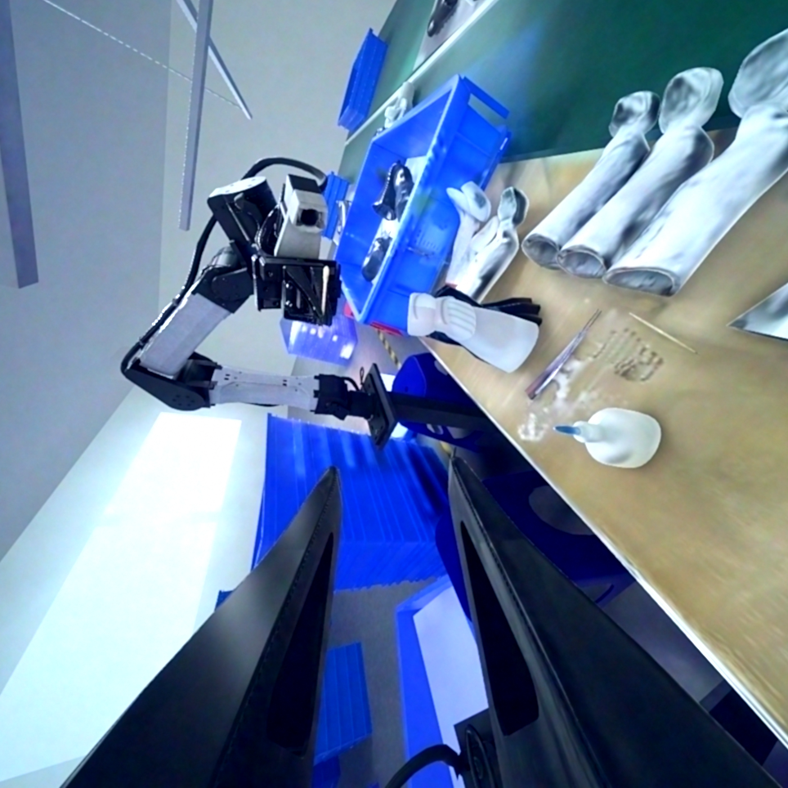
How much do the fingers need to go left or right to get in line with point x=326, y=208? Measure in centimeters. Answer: 6.2 cm left
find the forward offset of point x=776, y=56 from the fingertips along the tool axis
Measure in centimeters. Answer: 20.5 cm
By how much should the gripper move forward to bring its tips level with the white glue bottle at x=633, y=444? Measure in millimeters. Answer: 72 mm
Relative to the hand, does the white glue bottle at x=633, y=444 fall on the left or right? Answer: right
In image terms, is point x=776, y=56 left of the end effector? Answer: no
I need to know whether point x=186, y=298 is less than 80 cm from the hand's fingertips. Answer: yes
